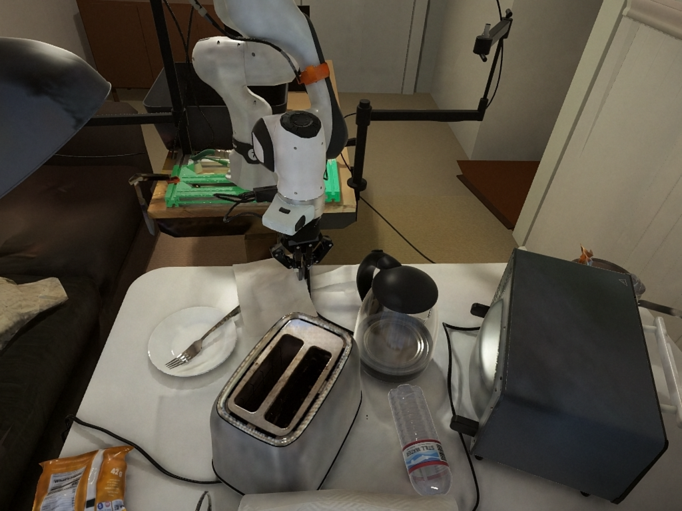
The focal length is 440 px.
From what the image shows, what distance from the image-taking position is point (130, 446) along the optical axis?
0.70 m

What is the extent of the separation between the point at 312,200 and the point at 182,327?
0.40 meters

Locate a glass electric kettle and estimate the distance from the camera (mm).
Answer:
(405, 348), 750 mm

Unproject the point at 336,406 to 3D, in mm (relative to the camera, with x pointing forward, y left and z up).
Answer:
(627, 6, -217)

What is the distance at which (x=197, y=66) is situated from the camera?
103.4cm

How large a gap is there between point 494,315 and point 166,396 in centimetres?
61.3

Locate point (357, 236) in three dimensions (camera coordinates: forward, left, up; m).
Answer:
(2.378, -0.089, 0.103)

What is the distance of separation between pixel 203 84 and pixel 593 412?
1.63m

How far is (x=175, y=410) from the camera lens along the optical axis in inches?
30.48

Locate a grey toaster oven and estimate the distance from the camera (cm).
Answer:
[591, 354], 65.9 cm

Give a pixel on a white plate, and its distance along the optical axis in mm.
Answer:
(218, 348), 877 mm

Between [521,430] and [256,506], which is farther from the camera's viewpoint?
[521,430]

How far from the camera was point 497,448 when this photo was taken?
0.68m

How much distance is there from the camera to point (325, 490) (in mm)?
590

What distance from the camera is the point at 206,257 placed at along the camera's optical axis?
219.1cm

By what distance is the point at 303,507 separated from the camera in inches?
21.87

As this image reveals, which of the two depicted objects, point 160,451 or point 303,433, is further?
point 160,451

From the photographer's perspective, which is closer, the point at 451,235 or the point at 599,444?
the point at 599,444

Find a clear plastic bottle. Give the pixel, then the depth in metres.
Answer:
(413,414), 0.728 metres

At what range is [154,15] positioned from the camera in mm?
1134

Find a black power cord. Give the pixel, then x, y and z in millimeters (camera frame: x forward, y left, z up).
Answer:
(152, 461), at (696, 301, -328)

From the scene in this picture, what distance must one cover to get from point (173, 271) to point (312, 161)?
51.2 centimetres
